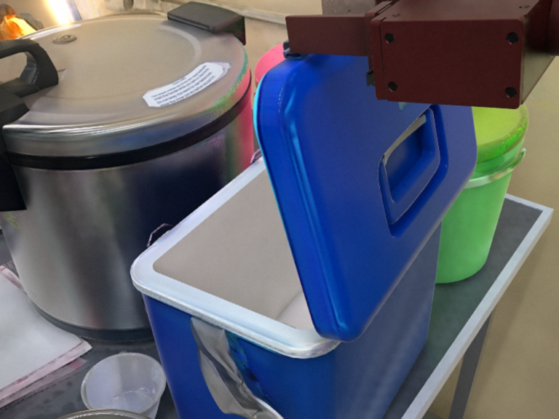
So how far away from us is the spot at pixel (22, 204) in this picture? Close to 71.3 cm.
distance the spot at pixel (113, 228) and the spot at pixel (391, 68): Estimated: 48.7 cm.
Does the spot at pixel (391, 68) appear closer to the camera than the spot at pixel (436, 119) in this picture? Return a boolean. True
